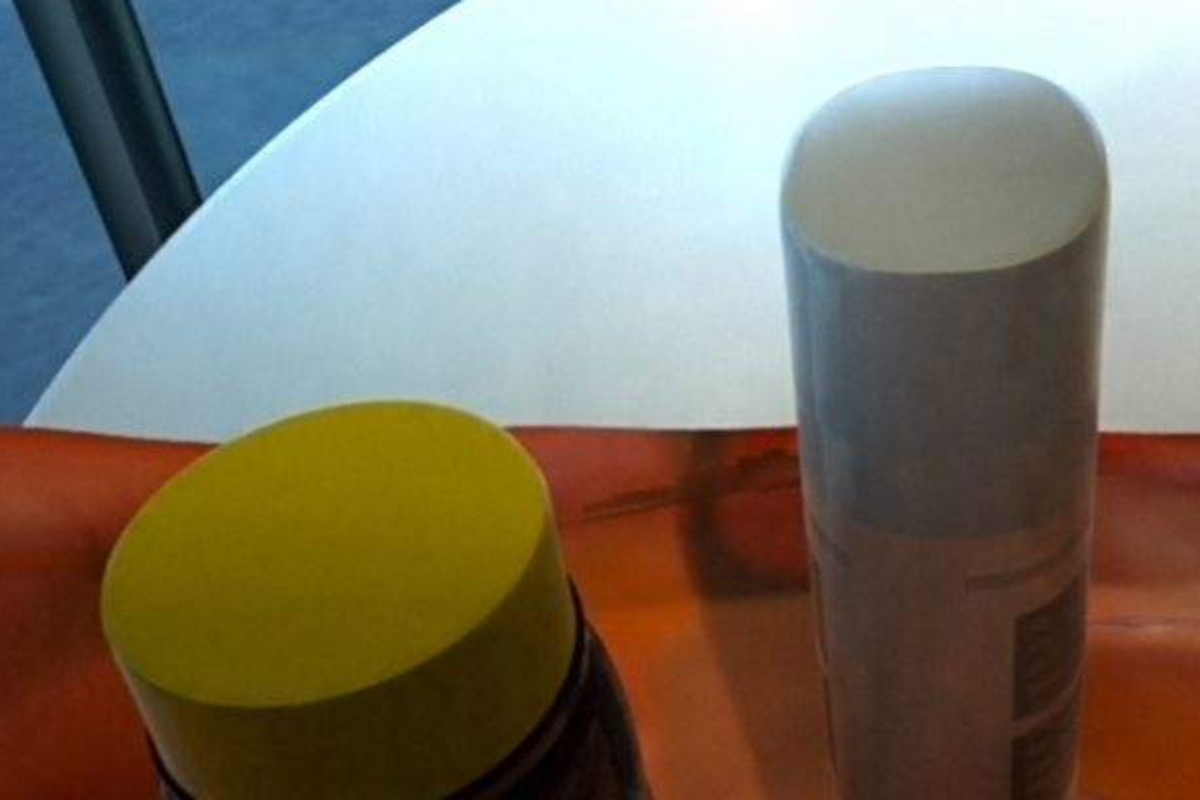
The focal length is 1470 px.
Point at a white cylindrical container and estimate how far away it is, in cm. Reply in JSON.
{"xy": [997, 577], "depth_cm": 14.8}
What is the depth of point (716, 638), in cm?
22.8
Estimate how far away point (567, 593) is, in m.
0.13
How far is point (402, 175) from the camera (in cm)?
42.2
